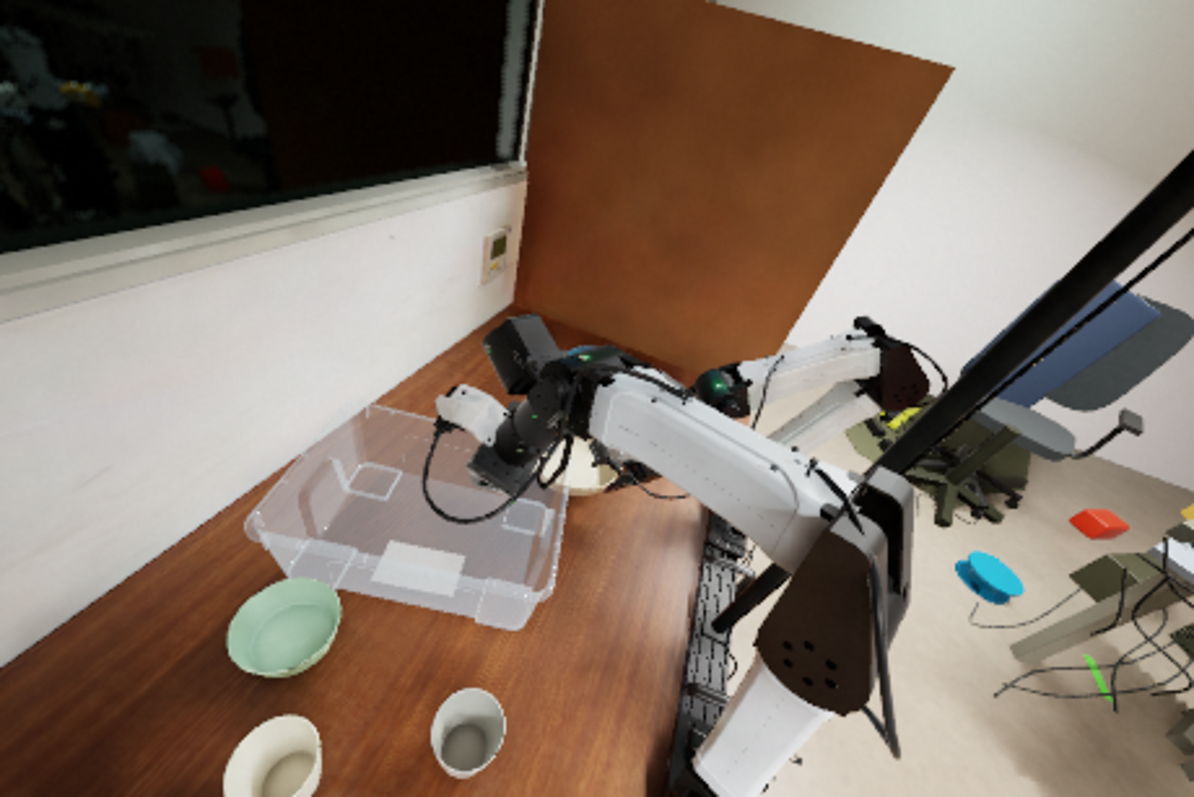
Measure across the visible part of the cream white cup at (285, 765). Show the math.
True span ≈ 8.6 cm
Endpoints: (225, 765), (321, 765)
Span in the image = 321 − 225 = 96 px
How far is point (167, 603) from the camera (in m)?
0.561
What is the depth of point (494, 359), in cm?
43.6
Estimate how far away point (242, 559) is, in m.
0.623
